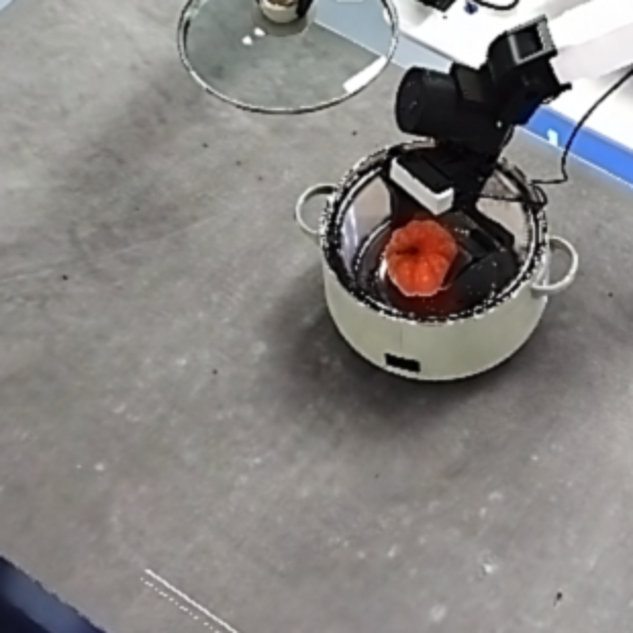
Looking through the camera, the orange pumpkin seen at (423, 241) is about 1.21 metres away.
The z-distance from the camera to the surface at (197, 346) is 1.33 metres.
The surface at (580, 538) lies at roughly 1.15 metres from the camera.
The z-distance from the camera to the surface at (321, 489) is 1.22 metres.
